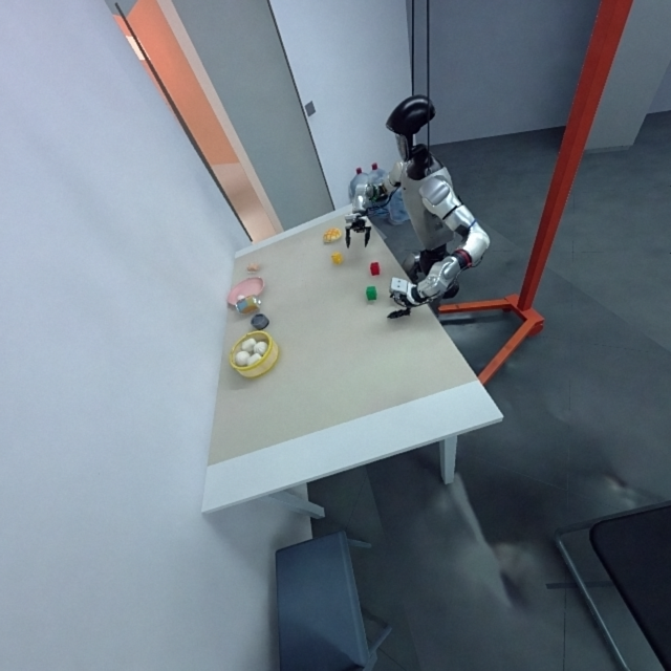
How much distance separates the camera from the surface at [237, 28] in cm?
164.7 centimetres.
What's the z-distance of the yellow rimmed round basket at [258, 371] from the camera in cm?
90.9 centimetres.
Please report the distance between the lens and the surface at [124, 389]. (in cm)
61.3 centimetres.
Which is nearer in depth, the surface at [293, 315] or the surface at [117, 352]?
The surface at [117, 352].
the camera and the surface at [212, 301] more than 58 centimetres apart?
Yep.
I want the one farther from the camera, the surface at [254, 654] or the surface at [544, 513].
The surface at [544, 513].
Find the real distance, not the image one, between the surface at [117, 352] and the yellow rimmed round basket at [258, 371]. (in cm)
38.6 centimetres.
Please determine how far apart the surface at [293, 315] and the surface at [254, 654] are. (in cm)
100.6 centimetres.
